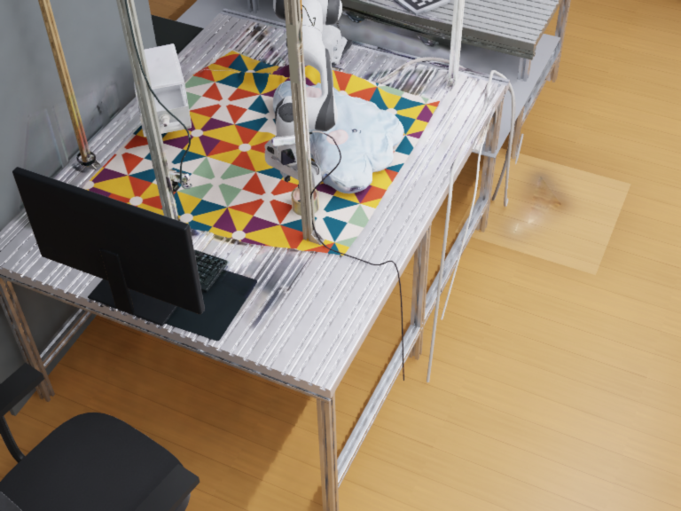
How far off is the spot at pixel (512, 445) from the spot at pixel (173, 73)?
(a) 1.7 m
(b) 1.0 m
(c) 2.9 m

a

From the camera, how far is the spot at pixel (409, 367)?
(a) 13.0 m
(b) 6.8 m
(c) 3.5 m

c

Depth to the spot at pixel (512, 445), please.
(a) 24.8 m
(b) 3.3 m
(c) 12.7 m
(d) 6.5 m

b

which one closer to camera, the spot at pixel (357, 247) or the spot at pixel (502, 203)?
(a) the spot at pixel (502, 203)
(b) the spot at pixel (357, 247)

b

Is the spot at pixel (258, 84) nearer than 9 m to the camera or not?
(a) No
(b) Yes

b

What's the distance between the spot at pixel (357, 247) and the spot at pixel (55, 84)?
(a) 10.5 m
(b) 5.0 m
(c) 1.1 m
(d) 2.4 m

c

i need the depth for the spot at pixel (55, 84)
(a) 1.8 m
(b) 5.5 m
(c) 3.1 m
(d) 9.7 m

c

